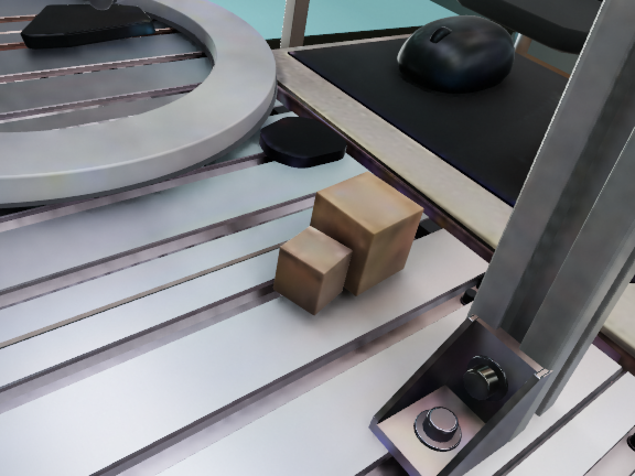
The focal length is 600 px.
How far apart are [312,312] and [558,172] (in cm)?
10.2

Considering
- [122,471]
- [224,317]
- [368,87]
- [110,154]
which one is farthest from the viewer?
[368,87]

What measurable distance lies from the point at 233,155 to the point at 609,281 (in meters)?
0.19

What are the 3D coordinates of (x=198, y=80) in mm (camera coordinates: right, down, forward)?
(-70, -93, 356)

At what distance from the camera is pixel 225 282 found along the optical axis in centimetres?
22.7

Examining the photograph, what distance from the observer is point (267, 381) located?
0.20 metres

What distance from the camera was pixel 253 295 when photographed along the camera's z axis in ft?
0.77

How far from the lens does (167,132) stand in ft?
0.90

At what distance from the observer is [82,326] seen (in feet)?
0.66

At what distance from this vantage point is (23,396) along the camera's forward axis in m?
0.19

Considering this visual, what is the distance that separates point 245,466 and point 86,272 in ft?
0.34

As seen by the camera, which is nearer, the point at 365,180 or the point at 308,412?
the point at 308,412

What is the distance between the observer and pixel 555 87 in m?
0.43

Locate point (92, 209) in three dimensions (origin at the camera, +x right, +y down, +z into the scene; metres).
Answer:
(-0.093, -0.012, 0.248)

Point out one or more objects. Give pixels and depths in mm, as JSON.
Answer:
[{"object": "smaller wooden block", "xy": [322, 260], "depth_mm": 213}, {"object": "mouse", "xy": [476, 63], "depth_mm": 387}]

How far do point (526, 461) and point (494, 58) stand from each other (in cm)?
28.5

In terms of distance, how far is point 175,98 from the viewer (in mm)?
334

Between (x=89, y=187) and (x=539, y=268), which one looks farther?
(x=89, y=187)
